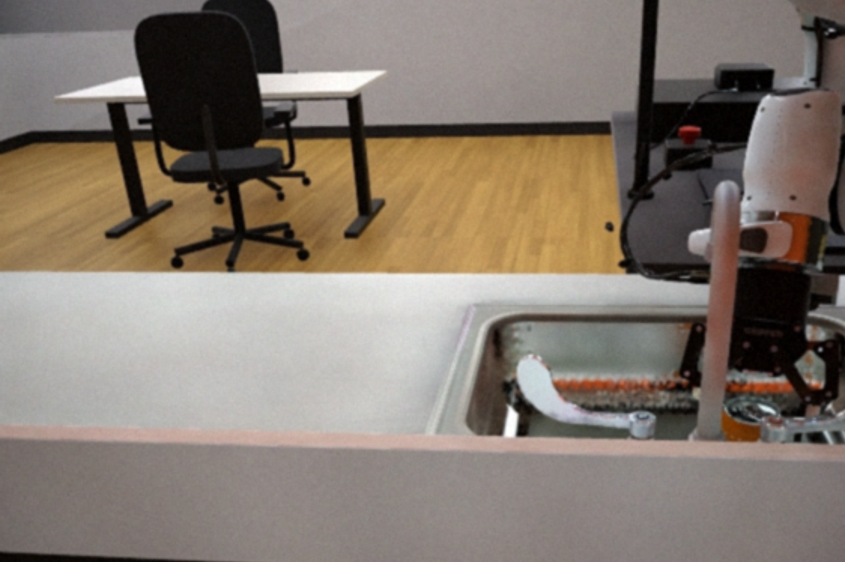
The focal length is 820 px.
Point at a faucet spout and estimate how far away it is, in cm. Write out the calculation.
Pixel: (722, 218)
Edges: (706, 435), (727, 180)
Span in pixels = √((727 - 706)² + (435 - 180)²) = 256 px
Real span ≈ 19.3 cm
Distance from the camera = focal length × real span / span in pixels = 820 × 19.3 / 256 = 61.8 cm
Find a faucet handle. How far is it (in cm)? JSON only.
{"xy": [641, 423], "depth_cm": 64.5}
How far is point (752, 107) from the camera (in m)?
1.80
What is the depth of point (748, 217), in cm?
79.9
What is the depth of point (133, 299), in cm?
111.5
